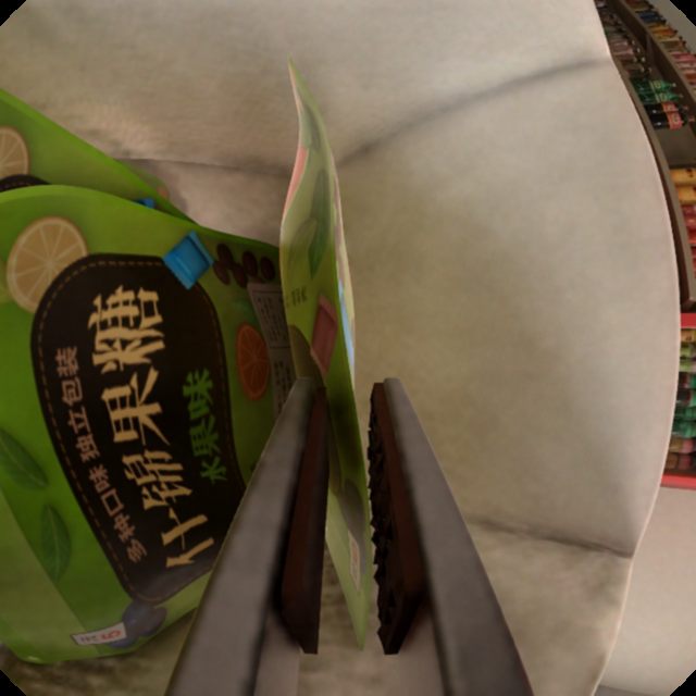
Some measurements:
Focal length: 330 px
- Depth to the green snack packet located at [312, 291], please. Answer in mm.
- 75 millimeters
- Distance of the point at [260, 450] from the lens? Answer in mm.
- 104 millimeters
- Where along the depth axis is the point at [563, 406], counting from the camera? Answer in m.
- 0.090 meters
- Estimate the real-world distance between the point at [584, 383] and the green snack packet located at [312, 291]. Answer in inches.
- 3.4 inches
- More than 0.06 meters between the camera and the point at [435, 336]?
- yes
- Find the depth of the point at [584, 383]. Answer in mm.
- 84 millimeters
